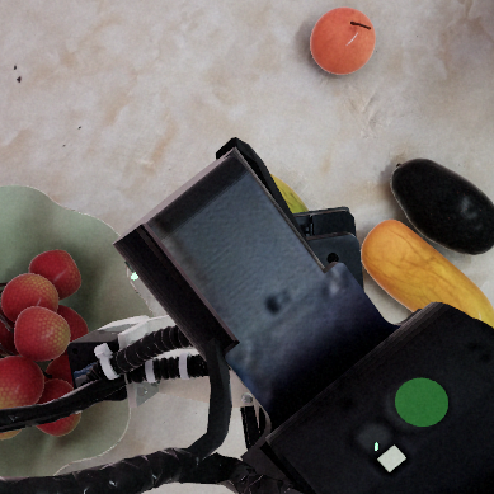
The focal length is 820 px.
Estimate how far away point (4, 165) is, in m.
0.671
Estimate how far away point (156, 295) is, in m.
0.298
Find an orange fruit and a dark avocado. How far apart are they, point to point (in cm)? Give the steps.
Orange fruit: at (344, 46), depth ~ 62.7 cm
Dark avocado: at (434, 205), depth ~ 59.3 cm
Gap in the image plane ~ 14.1 cm
Depth gap = 62.7 - 59.3 = 3.4 cm
Total distance = sqrt(gap in the image plane**2 + depth gap**2) = sqrt(14.1**2 + 3.4**2) = 14.5 cm
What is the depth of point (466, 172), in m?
0.640
